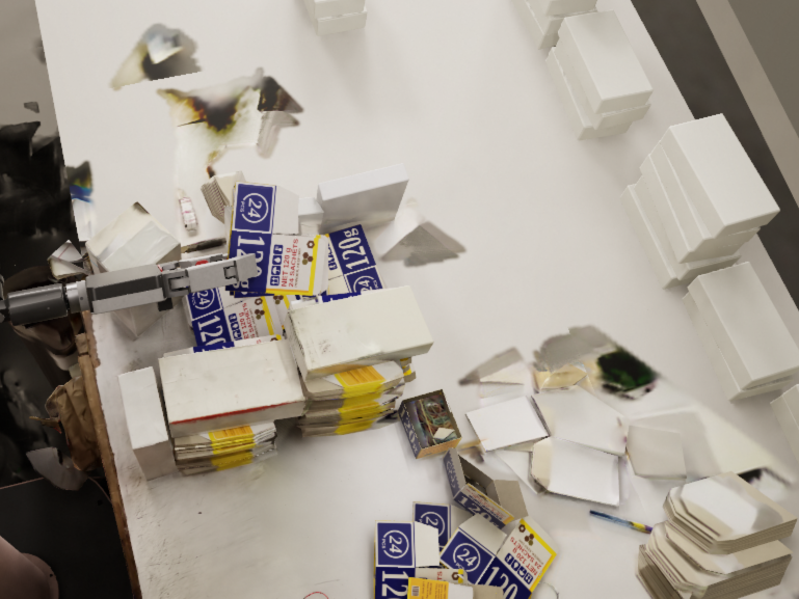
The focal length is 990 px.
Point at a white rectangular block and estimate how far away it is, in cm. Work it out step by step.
Location: (369, 327)
Endpoints: (291, 347), (423, 317)
Size in pixels = √((423 − 291)² + (347 − 317)²) = 135 px
Real size ≈ 23.8 cm
Distance from the camera = focal length × real size / size in pixels = 990 × 23.8 / 135 = 174.5 cm
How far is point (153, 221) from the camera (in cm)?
175.4
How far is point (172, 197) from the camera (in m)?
2.080
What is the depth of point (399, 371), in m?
1.715
